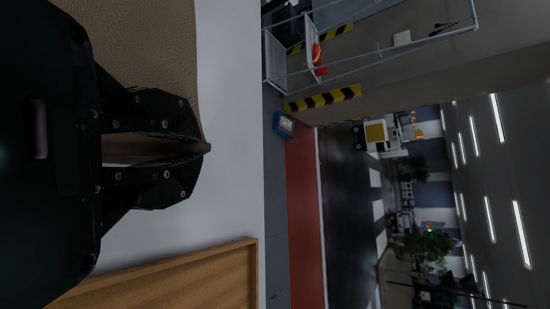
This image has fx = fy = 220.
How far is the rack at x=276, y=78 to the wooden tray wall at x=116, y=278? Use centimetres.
190.8 centimetres
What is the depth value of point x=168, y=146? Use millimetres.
188 millimetres
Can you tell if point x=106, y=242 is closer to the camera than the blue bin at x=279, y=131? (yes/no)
Yes
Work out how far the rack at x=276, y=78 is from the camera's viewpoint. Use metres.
1.977 metres
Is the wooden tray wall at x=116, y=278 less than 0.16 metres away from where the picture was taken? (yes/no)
No
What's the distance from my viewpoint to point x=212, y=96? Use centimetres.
46.7 centimetres
